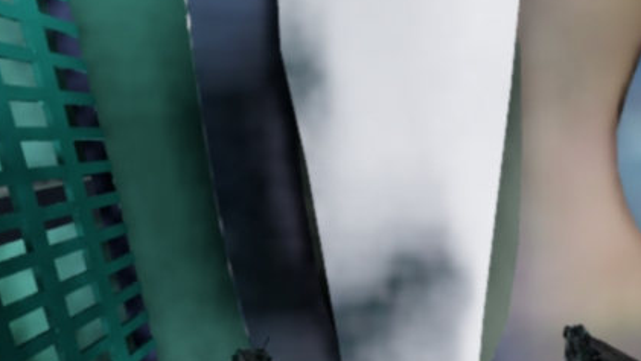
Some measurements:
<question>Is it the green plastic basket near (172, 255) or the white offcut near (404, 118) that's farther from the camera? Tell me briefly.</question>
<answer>the green plastic basket</answer>
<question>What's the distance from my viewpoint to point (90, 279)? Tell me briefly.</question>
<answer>Roughly 7.1 inches.</answer>
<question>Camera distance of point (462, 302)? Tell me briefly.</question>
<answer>It's about 4.9 inches away.</answer>
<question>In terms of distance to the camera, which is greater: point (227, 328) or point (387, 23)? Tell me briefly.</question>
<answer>Point (227, 328), I'd say.</answer>
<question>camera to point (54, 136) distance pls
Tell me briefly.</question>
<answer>Point (54, 136) sits about 6.9 inches away.</answer>
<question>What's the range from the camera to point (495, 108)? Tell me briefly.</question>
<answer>About 4.2 inches from the camera.</answer>
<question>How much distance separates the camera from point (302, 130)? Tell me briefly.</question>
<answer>4.8 inches from the camera.</answer>
